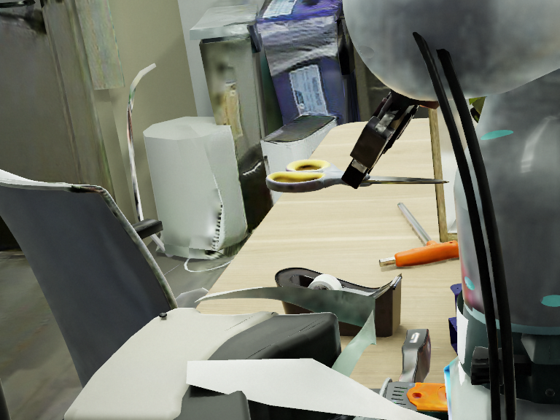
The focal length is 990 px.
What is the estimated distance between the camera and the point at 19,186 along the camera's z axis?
4.150 ft

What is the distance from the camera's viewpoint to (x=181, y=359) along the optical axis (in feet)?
2.14

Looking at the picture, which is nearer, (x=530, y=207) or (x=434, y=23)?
(x=434, y=23)

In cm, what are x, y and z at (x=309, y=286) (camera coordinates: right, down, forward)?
(3.6, 9.5, 122.0)

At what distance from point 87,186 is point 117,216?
6.6cm

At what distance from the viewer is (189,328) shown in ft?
2.27

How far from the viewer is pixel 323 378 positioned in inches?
24.82

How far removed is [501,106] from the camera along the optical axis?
1.927 ft

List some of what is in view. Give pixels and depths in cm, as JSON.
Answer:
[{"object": "yellow handled scissors", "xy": [298, 184], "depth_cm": 109.0}, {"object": "large orange hex key", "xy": [429, 251], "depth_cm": 137.2}]

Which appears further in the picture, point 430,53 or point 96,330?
point 96,330

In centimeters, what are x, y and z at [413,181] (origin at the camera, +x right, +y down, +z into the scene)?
(14.4, -3.1, 107.3)

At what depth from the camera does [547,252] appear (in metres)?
0.54

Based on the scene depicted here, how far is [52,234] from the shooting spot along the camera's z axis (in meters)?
1.43

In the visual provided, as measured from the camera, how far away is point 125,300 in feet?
4.58

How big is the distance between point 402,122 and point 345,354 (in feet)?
1.35

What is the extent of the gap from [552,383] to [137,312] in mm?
926

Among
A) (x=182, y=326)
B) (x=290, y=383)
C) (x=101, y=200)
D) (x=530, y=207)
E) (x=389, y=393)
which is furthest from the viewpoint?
(x=101, y=200)

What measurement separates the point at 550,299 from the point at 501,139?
0.10 meters
